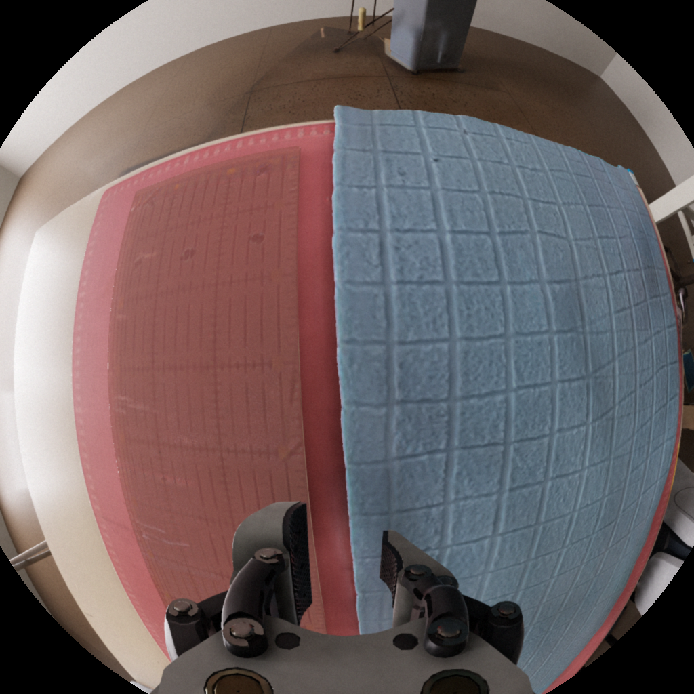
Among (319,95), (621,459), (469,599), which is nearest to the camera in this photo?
(469,599)

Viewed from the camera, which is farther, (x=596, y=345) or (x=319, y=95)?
(x=319, y=95)

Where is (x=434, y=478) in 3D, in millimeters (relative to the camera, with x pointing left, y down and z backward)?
(-48, 72, -134)

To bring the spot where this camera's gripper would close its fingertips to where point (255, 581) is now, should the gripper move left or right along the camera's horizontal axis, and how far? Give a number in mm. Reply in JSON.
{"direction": "left", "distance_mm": 23}

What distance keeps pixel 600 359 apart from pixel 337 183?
216mm

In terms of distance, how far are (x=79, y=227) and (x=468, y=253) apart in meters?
0.359

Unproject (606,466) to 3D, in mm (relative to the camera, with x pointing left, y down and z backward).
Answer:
(-196, 90, -127)

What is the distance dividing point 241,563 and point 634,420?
0.275 metres

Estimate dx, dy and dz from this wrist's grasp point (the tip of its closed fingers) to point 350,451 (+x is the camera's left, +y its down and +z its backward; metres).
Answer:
(-0.003, -0.041, -0.025)

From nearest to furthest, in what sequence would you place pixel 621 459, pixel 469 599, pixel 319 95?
pixel 469 599 < pixel 621 459 < pixel 319 95

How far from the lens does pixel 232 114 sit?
104.6 cm

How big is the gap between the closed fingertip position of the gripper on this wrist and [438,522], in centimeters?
5.8

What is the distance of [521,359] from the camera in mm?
138

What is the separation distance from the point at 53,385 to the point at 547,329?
41.3cm

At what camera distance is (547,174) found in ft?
0.492

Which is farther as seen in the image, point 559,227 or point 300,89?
point 300,89

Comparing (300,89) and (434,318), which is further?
(300,89)

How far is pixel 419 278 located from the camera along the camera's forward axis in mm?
145

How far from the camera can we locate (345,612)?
5.12 inches

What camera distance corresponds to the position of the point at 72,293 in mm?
163

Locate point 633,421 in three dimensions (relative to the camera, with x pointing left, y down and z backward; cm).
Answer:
(-23.0, 6.0, -12.9)

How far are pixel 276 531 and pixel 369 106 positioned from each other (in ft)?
5.222

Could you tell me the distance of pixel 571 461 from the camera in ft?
0.427

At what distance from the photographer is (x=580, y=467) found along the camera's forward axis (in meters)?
0.129

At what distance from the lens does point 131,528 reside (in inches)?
5.52

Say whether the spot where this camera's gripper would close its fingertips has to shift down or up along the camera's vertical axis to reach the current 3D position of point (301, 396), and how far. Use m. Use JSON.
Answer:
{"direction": "up", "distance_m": 0.069}

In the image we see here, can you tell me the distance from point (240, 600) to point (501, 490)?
150 millimetres
